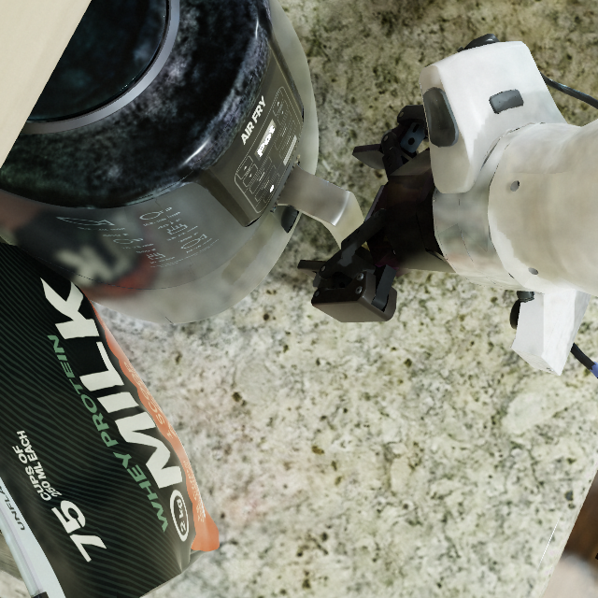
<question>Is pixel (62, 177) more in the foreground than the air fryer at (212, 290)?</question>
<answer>yes</answer>
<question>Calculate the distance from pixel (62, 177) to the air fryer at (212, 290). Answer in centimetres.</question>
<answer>21.0 centimeters</answer>
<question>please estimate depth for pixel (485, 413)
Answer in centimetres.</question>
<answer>85.2 centimeters</answer>
